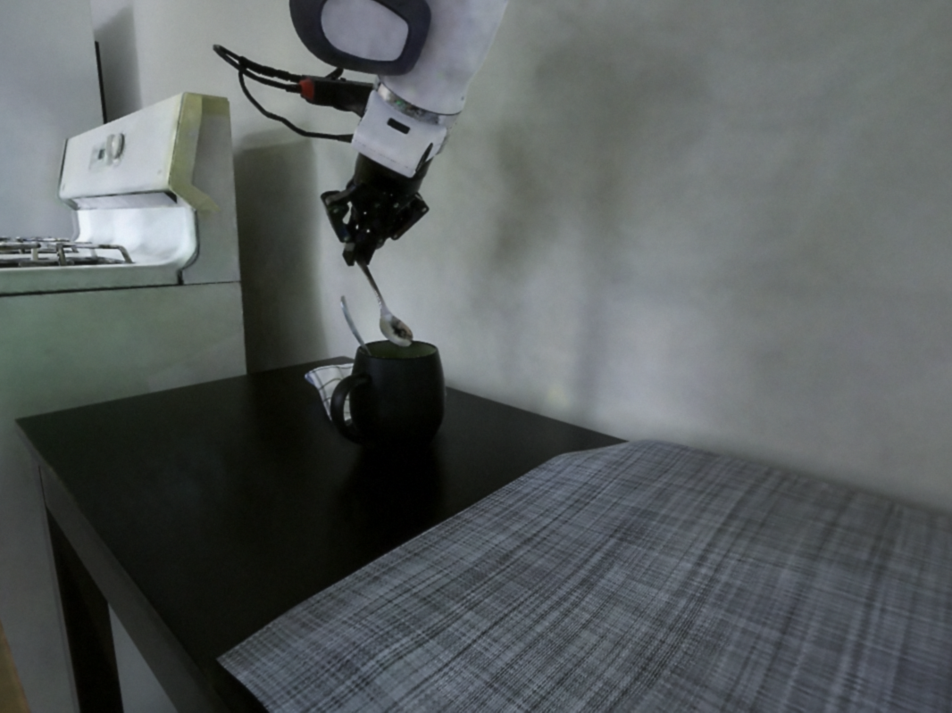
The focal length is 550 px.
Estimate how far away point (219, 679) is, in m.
0.300
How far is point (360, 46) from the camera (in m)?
0.446
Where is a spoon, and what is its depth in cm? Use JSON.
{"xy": [398, 329], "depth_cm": 64.7}
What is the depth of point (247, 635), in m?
0.332
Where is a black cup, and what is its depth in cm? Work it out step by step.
Location: (405, 418)
Opposite edges: (331, 397), (445, 397)
Apparent size = 445 − 331 = 114 px
True size ≈ 12.2 cm
Depth = focal length × true size ÷ apparent size = 550 × 12.2 ÷ 114 = 58.9 cm
